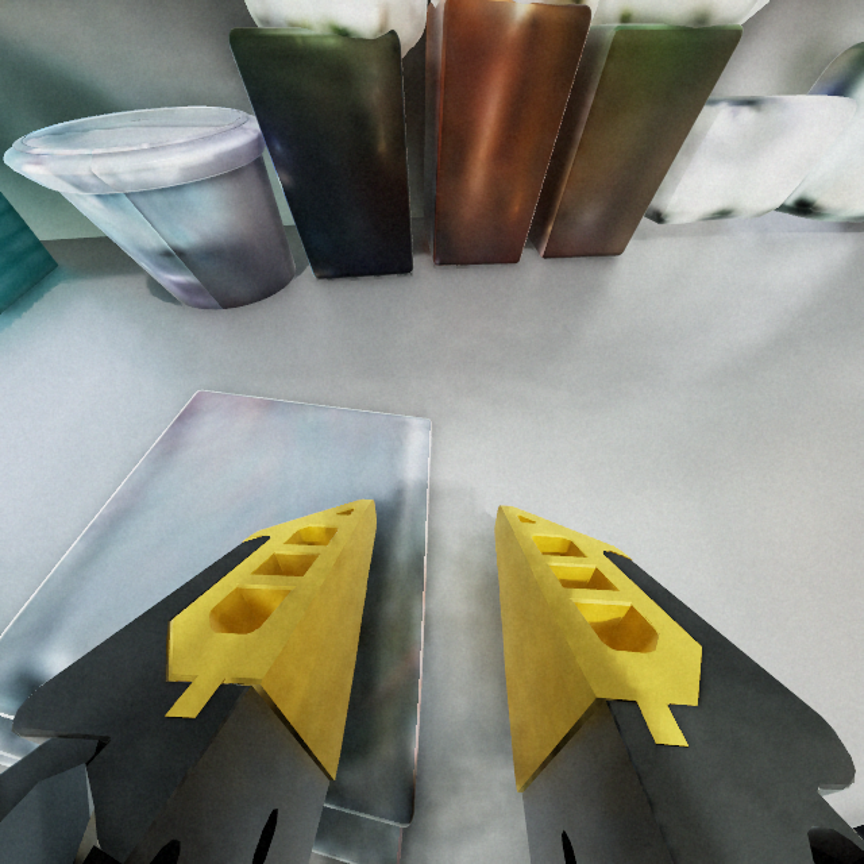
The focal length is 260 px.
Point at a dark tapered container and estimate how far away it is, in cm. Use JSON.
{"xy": [354, 123], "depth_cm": 16.2}
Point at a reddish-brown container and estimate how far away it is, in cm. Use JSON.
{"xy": [525, 69], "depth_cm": 16.0}
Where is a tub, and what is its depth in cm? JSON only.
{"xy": [108, 168], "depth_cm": 13.0}
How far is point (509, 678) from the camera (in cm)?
7.0
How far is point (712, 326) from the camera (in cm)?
20.7
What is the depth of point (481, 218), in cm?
22.1
